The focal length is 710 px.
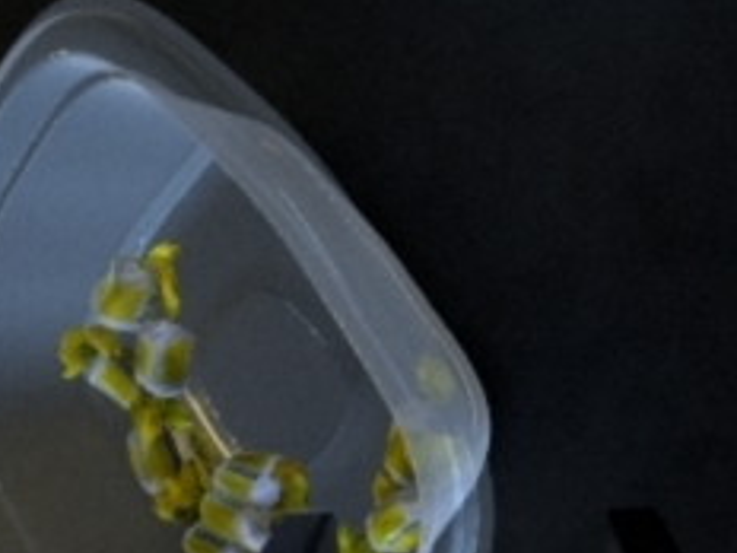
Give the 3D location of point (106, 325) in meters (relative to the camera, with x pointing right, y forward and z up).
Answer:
(-0.078, 0.240, -0.017)

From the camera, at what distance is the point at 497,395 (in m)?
0.18

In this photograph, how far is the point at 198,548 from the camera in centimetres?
22.9

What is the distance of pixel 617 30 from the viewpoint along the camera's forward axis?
0.15 m

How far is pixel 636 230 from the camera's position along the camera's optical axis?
5.98 inches

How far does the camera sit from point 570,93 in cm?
15.9

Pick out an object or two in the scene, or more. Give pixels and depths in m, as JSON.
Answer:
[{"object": "candy", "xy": [128, 284], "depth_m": 0.235}, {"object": "sweet", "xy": [281, 478], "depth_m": 0.203}]

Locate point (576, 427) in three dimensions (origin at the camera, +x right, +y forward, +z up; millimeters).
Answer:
(53, 164, -37)

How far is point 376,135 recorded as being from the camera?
19.2cm

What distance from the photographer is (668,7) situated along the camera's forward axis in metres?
0.14

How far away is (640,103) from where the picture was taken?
149mm
